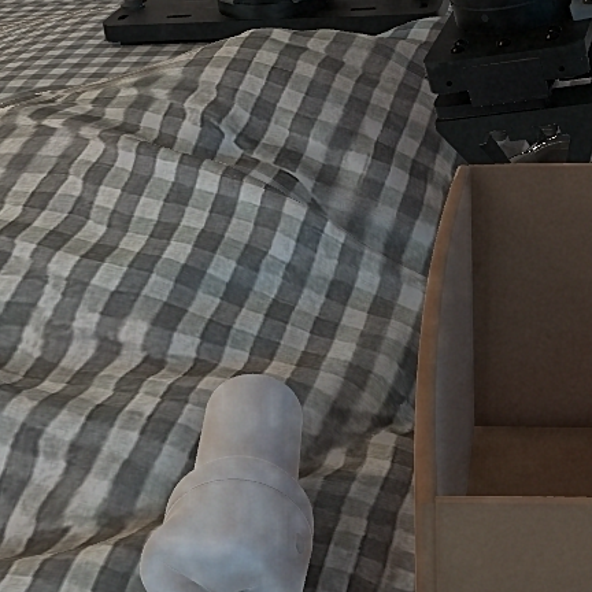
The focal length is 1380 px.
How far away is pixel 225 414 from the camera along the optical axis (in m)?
0.457

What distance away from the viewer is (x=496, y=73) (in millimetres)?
524

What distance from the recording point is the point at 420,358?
0.346 m

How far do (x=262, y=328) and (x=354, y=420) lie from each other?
0.054 metres

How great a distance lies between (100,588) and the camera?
432 millimetres

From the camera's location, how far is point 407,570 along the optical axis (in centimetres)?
45.4

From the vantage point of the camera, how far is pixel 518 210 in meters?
0.486

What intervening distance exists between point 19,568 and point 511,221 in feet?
0.666

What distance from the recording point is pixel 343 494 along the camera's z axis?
484 millimetres

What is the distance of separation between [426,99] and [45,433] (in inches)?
10.23

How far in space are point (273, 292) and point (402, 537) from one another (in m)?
0.133

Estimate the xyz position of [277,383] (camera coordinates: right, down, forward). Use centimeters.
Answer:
(-0.6, 3.0, 47.6)

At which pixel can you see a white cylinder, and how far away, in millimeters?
(233,569), 390 millimeters

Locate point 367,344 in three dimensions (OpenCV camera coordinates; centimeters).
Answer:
(2.9, 1.9, 55.1)

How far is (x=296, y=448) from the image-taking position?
456 mm
